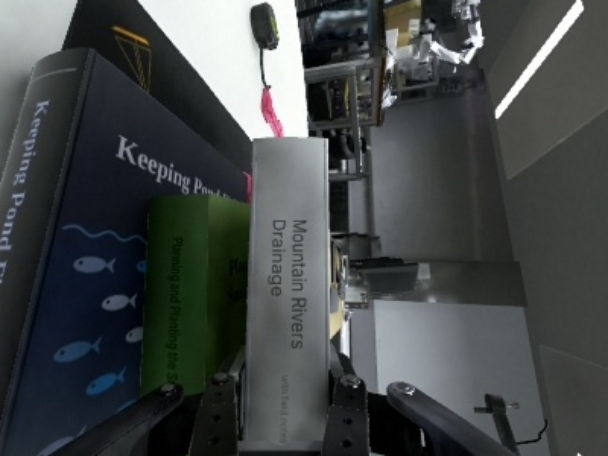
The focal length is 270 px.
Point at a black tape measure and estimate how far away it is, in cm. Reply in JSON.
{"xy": [259, 23], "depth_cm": 49.3}
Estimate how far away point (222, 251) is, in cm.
18.1
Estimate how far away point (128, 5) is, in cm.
23.0
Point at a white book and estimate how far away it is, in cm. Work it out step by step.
Position in the image: (283, 202)
Opposite edges: (247, 289), (329, 292)
Apparent span = √((329 - 247)² + (292 - 289)²) = 82 px
Actual span ≈ 3.8 cm
Depth = focal length · actual span / apparent span = 270 · 3.8 / 82 = 12.5 cm
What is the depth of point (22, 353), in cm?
11.0
